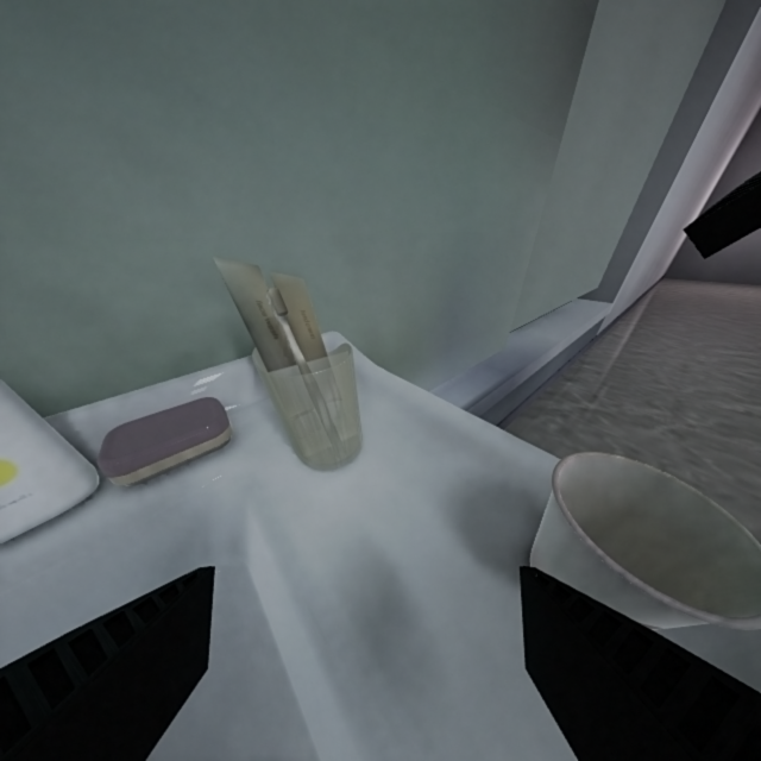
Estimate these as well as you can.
**Forward gap along the tool axis between gripper tips and the toothbrush at x=304, y=369? Reply in plain English.**
In the pointing direction, the distance still to close between the jaws and the toothbrush at x=304, y=369 is 0.136 m.

**How far is the mauve soap container at x=202, y=419 from where the fingertips are? Reply in plain English.**
Straight-line range from the fingertips to the mauve soap container at x=202, y=419: 0.250 m.

**Which vertical adjustment, up or down in the camera picture, aims the jaws straight at the translucent toiletry holder at x=328, y=436? Reply in plain English.**
Aiming the end effector at the translucent toiletry holder at x=328, y=436 requires, in the camera image, a move up.

**distance left right from fingers to the toothbrush at x=304, y=369? Reply in plain English.**
The lateral move that lines the hand up with the toothbrush at x=304, y=369 is 0.071 m to the left.

**What is the distance that the fingertips are from the rounded rectangular block at x=175, y=461? Reply in plain English.**
Measured from the fingertips, the rounded rectangular block at x=175, y=461 is 0.245 m away.

**Which direction along each gripper axis, and how far, to get the fingertips on the point at x=500, y=598? Reply in plain English.**
For the jaws to reach the point at x=500, y=598, they need to travel 0.081 m to the right, 0.063 m down and 0.073 m forward.

**How far in the gripper's pointing direction does the point at x=498, y=679 lie beyond the fingertips? Reply in plain English.**
Projected onto the approach axis, the distance from the fingertips to the point at x=498, y=679 comes to 0.048 m.

